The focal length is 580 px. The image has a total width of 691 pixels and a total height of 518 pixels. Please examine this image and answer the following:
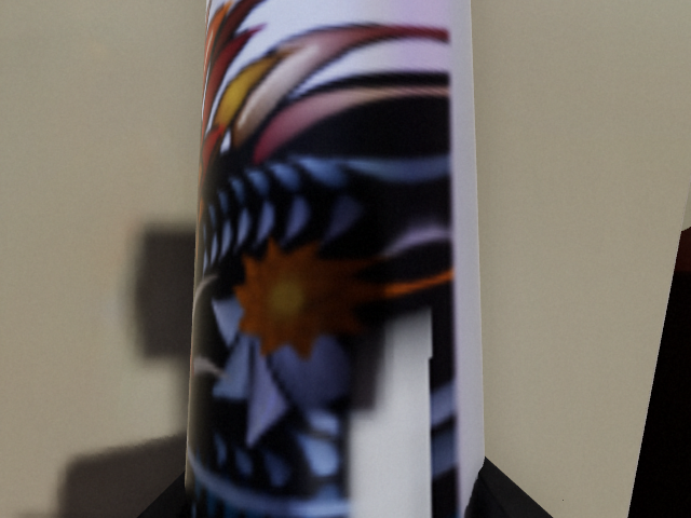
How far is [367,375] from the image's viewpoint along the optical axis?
0.261 feet

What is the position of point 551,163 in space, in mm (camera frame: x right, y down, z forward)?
(51, -24, 143)

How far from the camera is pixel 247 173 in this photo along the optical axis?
84 mm

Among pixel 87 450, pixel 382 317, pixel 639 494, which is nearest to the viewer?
pixel 382 317

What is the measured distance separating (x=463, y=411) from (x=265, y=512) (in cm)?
3.4

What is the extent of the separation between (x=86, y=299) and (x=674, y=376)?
172mm

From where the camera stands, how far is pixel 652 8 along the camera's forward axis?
0.148 m

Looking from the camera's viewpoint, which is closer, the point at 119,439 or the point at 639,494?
the point at 119,439

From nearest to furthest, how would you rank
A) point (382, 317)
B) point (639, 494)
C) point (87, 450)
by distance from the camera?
point (382, 317) → point (87, 450) → point (639, 494)

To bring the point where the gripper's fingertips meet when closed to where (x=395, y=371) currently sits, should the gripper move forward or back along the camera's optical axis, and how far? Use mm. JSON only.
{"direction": "back", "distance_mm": 26}

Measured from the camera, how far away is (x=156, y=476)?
0.440 feet

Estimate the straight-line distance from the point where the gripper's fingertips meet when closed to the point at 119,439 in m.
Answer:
0.058

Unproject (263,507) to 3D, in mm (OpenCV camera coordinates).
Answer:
(-11, 33, 76)

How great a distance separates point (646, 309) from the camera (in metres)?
0.140

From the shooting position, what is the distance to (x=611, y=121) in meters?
0.145

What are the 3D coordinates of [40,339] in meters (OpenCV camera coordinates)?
(-0.073, 0.019, 0.137)

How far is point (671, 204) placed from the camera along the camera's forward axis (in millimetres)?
142

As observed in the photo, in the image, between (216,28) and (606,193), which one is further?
(606,193)

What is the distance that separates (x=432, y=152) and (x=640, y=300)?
0.080 metres

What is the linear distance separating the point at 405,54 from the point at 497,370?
3.17 inches

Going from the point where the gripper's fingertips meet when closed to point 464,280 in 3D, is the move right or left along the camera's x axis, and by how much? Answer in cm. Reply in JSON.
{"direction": "right", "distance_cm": 2.1}

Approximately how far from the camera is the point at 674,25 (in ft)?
0.485

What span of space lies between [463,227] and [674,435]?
126 millimetres

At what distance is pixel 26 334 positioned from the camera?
0.451 ft

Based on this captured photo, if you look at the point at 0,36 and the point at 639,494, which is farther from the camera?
the point at 639,494

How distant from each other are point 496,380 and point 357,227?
0.241ft

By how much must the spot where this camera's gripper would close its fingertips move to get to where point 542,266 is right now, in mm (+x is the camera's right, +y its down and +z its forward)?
(50, -40, 33)
